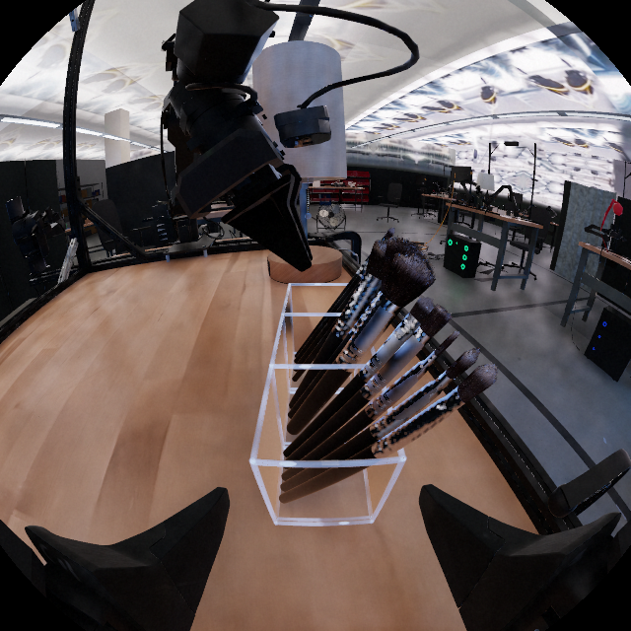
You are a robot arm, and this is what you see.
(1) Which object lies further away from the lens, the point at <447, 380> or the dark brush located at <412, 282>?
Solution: the dark brush located at <412, 282>
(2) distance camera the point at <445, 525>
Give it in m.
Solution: 0.066 meters
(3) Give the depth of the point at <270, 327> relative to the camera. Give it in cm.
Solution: 32.8 centimeters
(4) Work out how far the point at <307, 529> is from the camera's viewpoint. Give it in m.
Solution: 0.122 meters
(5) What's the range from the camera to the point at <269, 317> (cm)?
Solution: 35.0 centimeters
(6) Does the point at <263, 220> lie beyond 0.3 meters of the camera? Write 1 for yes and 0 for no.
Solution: 0
